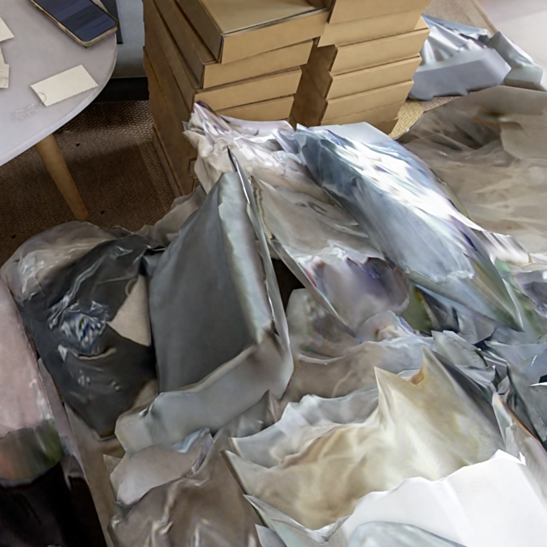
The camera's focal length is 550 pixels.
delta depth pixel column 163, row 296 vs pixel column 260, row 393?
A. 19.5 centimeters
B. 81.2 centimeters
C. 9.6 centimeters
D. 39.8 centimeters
A.
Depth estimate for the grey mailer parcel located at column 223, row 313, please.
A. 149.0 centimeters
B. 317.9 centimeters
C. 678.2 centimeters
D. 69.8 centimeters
D.
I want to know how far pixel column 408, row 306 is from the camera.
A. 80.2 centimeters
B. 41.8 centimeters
A.
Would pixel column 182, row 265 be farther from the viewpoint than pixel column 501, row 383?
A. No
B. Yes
B.
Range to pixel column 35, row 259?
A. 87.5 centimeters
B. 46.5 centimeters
A.
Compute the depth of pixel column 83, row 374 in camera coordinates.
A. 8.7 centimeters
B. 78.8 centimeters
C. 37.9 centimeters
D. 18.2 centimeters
B.
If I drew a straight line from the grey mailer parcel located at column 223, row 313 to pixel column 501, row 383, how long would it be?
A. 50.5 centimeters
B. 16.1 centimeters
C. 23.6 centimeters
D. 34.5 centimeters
D.
